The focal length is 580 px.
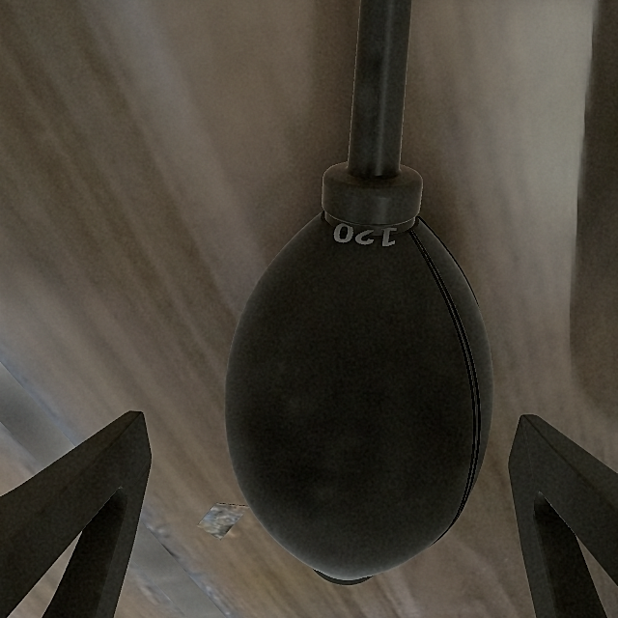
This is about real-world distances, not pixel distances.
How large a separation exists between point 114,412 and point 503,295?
0.357ft

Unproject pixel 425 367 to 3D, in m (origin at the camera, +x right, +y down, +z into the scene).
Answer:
(0.018, 0.009, 0.089)

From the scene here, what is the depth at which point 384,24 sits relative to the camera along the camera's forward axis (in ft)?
0.26

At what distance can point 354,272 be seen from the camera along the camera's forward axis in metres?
0.09

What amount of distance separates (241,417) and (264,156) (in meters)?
0.05

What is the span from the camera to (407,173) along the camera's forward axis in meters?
0.09

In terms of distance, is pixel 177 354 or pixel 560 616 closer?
pixel 560 616

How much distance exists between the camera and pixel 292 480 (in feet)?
0.32

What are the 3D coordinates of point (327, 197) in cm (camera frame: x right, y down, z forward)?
(0.3, -1.8, 9.1)

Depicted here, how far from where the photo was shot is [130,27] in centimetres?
10.3

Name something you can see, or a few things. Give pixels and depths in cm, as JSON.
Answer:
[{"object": "black air blower", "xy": [375, 381], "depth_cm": 8.7}]

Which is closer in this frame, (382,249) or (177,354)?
(382,249)

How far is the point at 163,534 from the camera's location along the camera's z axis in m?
0.20

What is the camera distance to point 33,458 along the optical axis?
176 mm

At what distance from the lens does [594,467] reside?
0.09 metres

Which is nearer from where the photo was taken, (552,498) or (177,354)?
(552,498)

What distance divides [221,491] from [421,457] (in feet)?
0.35

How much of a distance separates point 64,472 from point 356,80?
7.3 centimetres
